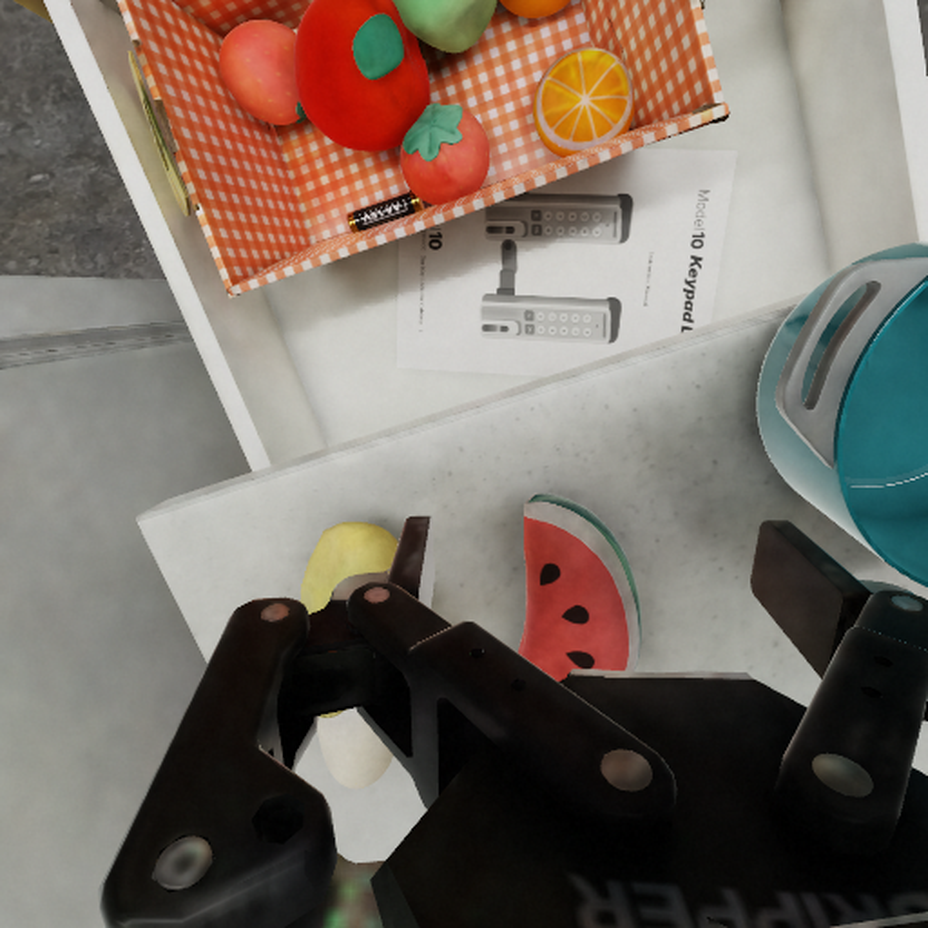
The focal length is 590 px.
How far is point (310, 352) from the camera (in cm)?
43.1
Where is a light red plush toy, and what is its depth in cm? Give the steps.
Location: (441, 169)
Opposite edges: (401, 154), (488, 154)
Apparent span = 488 - 401 = 87 px
Actual span ≈ 5.2 cm
Distance from the camera = focal length × actual span / apparent span = 590 × 5.2 / 87 = 35.3 cm
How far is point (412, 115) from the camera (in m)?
0.334
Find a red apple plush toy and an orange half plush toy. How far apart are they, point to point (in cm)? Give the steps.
Red apple plush toy: pixel (354, 80), depth ≈ 30.6 cm
Orange half plush toy: pixel (564, 122), depth ≈ 33.0 cm
Offset in the image plane ≈ 11.4 cm
Depth offset = 33.0 - 30.6 = 2.4 cm
Distance = √(offset in the image plane² + depth offset²) = √(11.4² + 2.4²) = 11.6 cm
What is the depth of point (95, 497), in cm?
37.4
